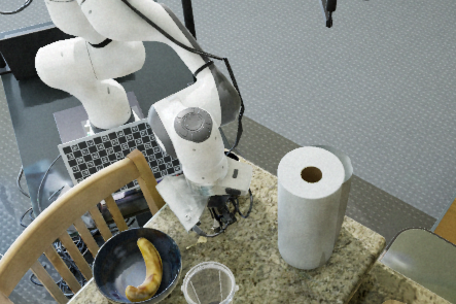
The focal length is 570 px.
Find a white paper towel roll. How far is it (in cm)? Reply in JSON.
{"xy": [310, 241], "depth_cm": 119.5}
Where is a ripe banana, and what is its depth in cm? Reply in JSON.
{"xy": [148, 257], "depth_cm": 125.5}
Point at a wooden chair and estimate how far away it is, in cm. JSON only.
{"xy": [9, 263], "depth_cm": 121.5}
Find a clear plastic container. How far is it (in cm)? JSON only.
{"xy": [213, 296], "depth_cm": 121.4}
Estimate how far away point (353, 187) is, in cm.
264.4
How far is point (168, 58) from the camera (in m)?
2.000
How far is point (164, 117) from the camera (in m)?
1.061
